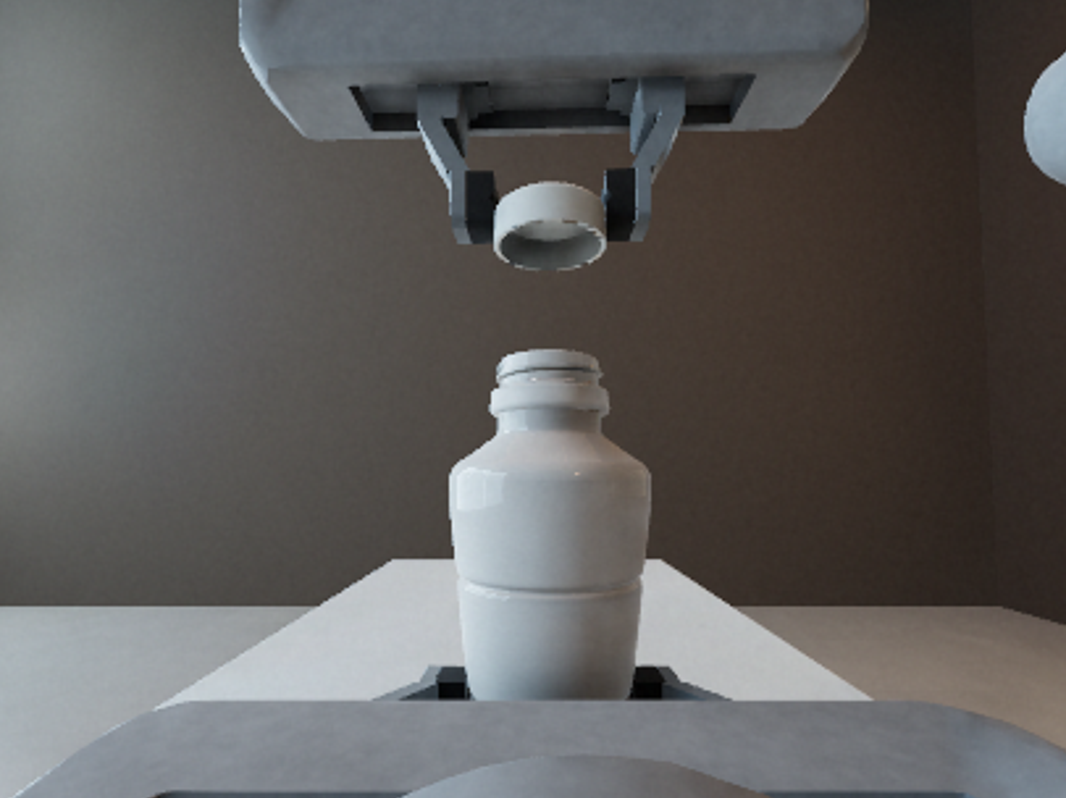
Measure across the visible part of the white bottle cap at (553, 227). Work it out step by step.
Physical span ≈ 3.5 cm
Endpoints: (496, 227), (605, 227)
Span in pixels = 605 - 496 = 109 px
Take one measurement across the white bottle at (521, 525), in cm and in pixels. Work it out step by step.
Physical span ≈ 5.9 cm
Endpoints: (452, 525), (647, 525)
Span in pixels = 647 - 452 = 195 px
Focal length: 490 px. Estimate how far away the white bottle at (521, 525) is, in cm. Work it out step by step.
Depth = focal length × physical span / span in pixels = 490 × 5.9 / 195 = 14.8 cm
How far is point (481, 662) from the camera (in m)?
0.144
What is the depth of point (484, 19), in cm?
15.5
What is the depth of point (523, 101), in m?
0.179
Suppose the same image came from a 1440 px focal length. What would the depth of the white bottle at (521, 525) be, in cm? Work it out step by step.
Depth = focal length × physical span / span in pixels = 1440 × 5.9 / 195 = 43.6 cm
